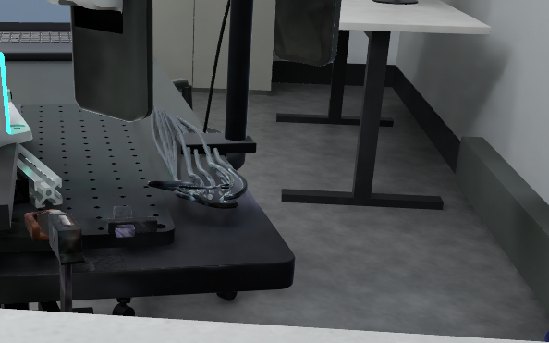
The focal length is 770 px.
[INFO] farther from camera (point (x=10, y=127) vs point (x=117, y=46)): point (x=10, y=127)
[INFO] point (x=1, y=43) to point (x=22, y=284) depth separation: 85 centimeters
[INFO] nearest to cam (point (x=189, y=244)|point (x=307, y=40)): point (x=307, y=40)
